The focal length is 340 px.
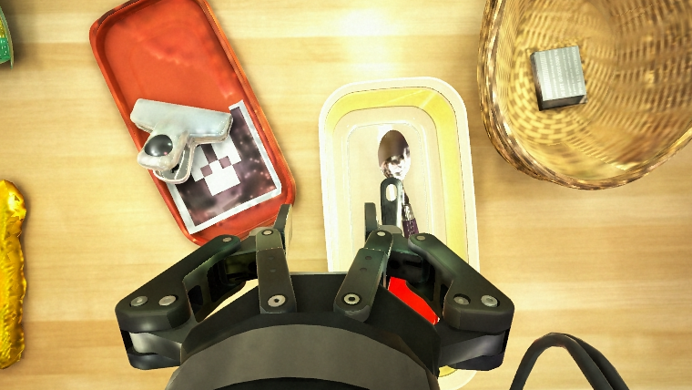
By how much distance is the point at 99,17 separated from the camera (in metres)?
0.324

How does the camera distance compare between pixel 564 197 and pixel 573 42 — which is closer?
pixel 573 42

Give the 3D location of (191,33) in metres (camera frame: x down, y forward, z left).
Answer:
(-0.151, 0.322, 0.145)

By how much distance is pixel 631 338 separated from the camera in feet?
1.090

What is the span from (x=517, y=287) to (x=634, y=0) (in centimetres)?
26.8

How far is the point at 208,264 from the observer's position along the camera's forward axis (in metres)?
0.146

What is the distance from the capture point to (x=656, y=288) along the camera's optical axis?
33.1 centimetres

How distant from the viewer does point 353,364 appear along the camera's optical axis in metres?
0.067

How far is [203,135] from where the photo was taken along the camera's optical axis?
30.4 cm

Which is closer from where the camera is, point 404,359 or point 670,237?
point 404,359

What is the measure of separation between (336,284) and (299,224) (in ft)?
0.662

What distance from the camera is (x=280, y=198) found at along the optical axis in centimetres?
32.6

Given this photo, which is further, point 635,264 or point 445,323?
point 635,264

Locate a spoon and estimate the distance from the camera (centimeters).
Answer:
[397,164], 32.1 centimeters

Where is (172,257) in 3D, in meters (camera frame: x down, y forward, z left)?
(0.060, 0.331, 0.167)

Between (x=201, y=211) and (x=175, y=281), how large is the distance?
207mm

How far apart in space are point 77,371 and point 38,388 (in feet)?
0.138

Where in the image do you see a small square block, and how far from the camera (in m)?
(550, 84), 0.295 m

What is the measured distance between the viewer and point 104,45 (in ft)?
1.055
